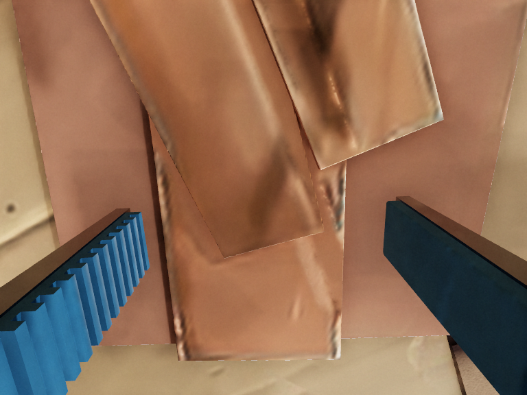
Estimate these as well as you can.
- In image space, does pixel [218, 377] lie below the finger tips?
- yes
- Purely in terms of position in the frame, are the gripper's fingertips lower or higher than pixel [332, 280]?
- higher
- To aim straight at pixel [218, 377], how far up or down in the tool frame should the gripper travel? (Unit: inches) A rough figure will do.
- 3 inches down
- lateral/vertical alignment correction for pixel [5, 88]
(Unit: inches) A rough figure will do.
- 3 inches to the left, then 2 inches up
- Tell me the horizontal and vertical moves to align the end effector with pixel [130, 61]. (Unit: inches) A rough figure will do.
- 1 inch to the left, then 2 inches up
